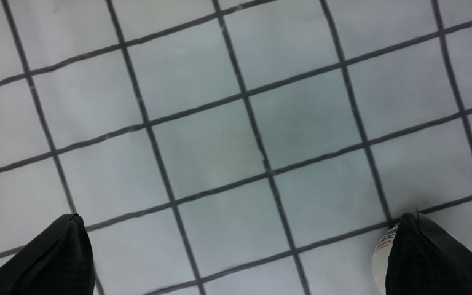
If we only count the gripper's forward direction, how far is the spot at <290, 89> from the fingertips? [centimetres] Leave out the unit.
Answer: 12.1
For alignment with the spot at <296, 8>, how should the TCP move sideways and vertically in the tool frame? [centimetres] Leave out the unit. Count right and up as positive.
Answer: [2.6, 2.4]
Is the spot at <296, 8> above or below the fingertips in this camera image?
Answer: above
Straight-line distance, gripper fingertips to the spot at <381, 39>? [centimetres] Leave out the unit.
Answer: 14.6
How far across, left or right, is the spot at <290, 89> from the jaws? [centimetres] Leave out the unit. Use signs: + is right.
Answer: 2.3
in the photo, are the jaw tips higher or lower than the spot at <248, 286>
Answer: higher
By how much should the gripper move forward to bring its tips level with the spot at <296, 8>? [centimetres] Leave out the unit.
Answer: 13.8
